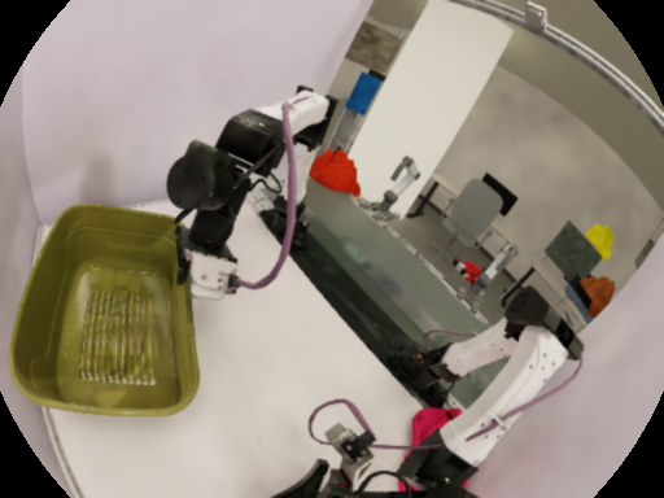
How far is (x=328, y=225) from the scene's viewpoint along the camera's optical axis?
93.9cm

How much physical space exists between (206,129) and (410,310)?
0.882 metres

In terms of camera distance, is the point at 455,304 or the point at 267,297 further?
the point at 455,304

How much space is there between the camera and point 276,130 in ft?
0.934

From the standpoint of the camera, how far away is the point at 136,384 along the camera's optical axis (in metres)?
0.293

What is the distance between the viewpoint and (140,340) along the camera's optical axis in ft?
1.159

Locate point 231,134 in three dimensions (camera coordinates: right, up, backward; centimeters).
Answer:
(-12.8, 14.6, -27.6)

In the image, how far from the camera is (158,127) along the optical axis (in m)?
0.542

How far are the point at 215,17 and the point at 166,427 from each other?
0.932 m

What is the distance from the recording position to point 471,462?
0.597ft

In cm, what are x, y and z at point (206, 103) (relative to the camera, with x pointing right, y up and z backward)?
(-38.0, 44.3, -59.9)

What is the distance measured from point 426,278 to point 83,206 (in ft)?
3.581

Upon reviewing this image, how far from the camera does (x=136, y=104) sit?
1.454 feet

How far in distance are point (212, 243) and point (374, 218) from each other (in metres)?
0.950

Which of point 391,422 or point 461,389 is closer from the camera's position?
point 391,422

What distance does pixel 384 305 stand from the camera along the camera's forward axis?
72.9 centimetres

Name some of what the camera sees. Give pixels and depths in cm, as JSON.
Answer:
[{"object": "olive green plastic bin", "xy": [109, 317], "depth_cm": 33.8}, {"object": "orange-red crumpled cloth", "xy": [333, 166], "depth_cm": 115.7}]
